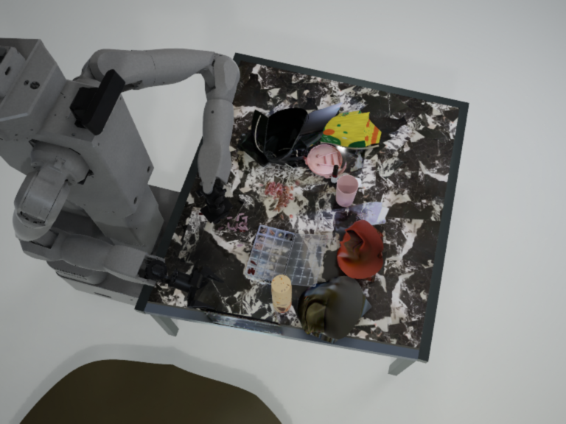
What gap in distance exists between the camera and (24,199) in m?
1.42

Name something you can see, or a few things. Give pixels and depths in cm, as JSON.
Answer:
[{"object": "black bag", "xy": [307, 127], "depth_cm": 214.3}, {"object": "cream speckled cylinder", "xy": [279, 283], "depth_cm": 171.1}, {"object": "pink round case", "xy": [327, 157], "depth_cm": 216.8}, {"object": "olive-grey pouch", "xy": [341, 309], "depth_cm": 186.0}, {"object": "clear compartment box", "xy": [270, 268], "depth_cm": 197.9}, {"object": "rust-red container", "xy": [357, 263], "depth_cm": 194.6}]

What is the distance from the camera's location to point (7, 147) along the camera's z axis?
1.56 metres

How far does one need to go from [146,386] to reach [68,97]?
1206 millimetres

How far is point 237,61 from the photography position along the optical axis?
2.38 m

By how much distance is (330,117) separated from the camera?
2.19 m

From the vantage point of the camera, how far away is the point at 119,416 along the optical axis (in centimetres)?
211.2

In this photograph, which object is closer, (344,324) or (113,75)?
(113,75)

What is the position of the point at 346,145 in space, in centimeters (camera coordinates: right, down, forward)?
(25.2, -26.7, 217.2)

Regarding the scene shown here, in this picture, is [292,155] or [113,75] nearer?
[113,75]

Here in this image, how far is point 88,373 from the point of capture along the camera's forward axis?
2147 millimetres

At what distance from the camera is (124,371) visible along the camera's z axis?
84.95 inches

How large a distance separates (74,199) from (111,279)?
53.7cm

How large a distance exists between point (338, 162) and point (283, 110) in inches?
12.14

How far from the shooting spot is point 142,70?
165.9 centimetres

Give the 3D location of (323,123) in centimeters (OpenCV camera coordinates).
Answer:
(16.4, -35.6, 217.6)

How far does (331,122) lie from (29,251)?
47.44 inches

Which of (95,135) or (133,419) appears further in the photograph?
(133,419)
